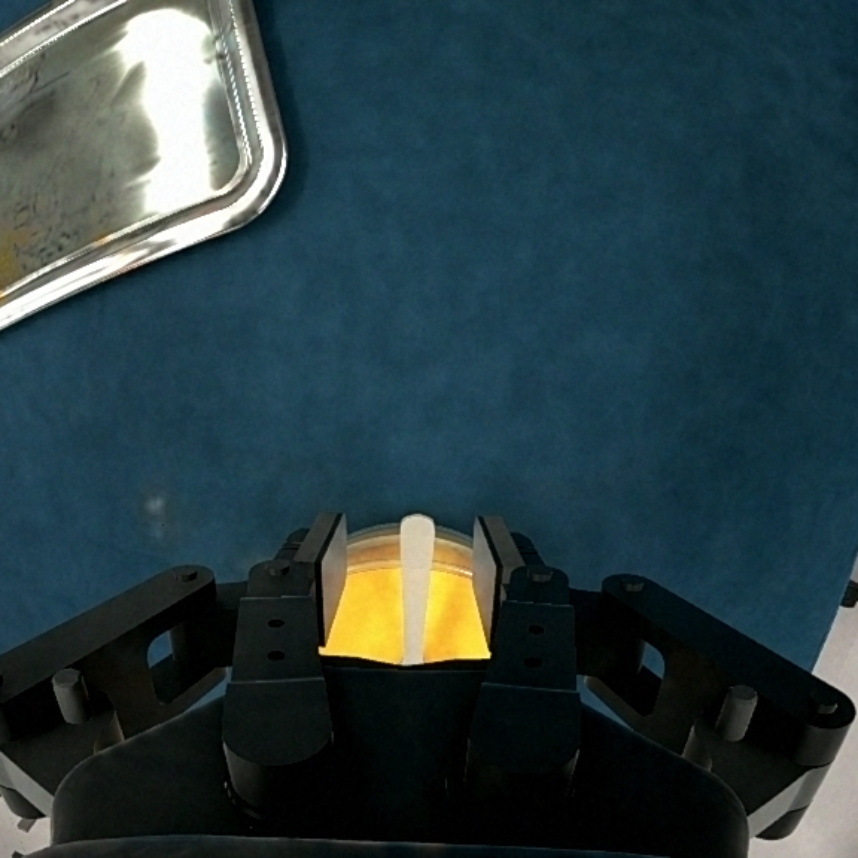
sideways alignment to point <48, 9>: left 204 mm
end effector lateral offset to the silver tray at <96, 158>: left 162 mm
finger-to-white spoon gap: 23 mm
required lateral move for point <87, 85>: left
wrist frame vert delta from the gripper axis to the silver tray: up 156 mm
forward reach from the jaw tips to the silver tray: 104 mm
